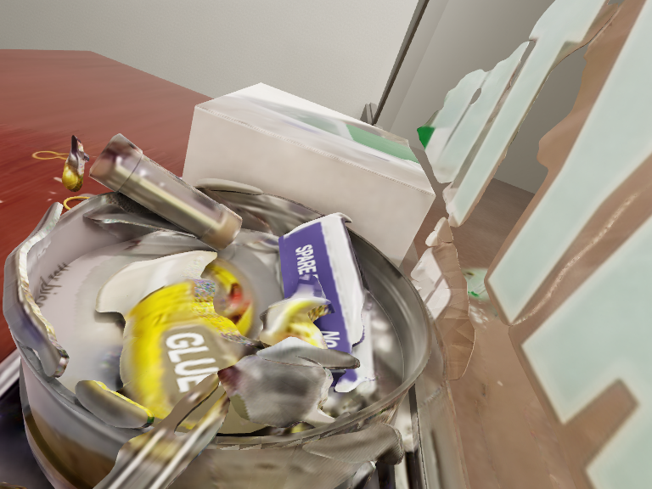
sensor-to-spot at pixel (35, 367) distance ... 13.1 cm
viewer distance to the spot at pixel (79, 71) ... 70.4 cm
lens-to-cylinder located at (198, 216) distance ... 24.7 cm
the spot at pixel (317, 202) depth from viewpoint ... 30.0 cm
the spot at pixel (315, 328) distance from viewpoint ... 19.4 cm
